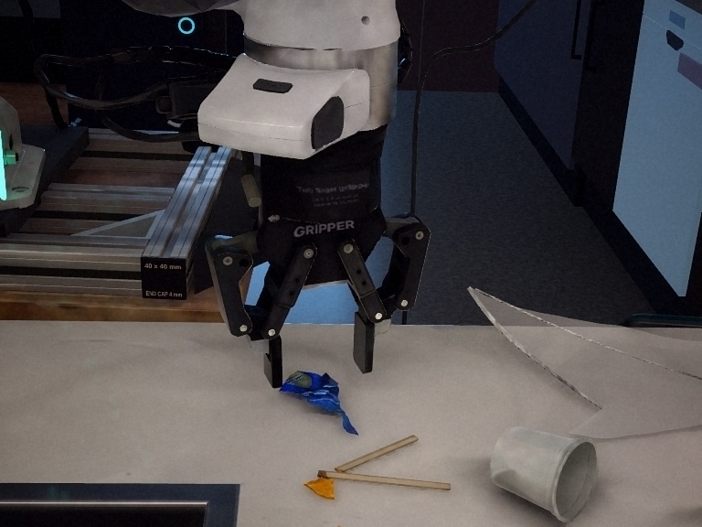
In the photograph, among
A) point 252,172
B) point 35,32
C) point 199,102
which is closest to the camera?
point 252,172

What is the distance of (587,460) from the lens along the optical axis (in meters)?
0.588

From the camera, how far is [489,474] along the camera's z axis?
61.3cm

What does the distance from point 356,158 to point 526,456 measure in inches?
7.55

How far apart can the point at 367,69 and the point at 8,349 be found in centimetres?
35.1

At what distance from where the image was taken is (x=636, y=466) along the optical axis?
627 mm

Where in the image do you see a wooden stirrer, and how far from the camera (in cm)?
(428, 486), 59.7 cm

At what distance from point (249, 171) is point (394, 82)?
0.096 m

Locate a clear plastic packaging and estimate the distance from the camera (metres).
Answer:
(655, 367), 0.716 metres

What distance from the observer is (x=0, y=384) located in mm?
685

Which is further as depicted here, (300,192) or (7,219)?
(7,219)

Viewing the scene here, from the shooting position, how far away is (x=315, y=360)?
0.730 meters

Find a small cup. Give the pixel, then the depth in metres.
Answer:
[562, 485], 0.595 metres

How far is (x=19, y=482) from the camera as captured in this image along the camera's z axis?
589mm

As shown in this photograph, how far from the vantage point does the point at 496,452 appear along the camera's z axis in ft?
1.914

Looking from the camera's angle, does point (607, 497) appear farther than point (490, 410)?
No

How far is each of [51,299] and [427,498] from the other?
17.75 inches

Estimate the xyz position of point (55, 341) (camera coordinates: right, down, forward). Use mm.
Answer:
(-214, 57, 741)

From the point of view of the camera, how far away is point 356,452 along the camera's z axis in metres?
0.629

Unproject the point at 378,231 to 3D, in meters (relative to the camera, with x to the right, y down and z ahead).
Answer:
(0.017, -0.019, 0.632)
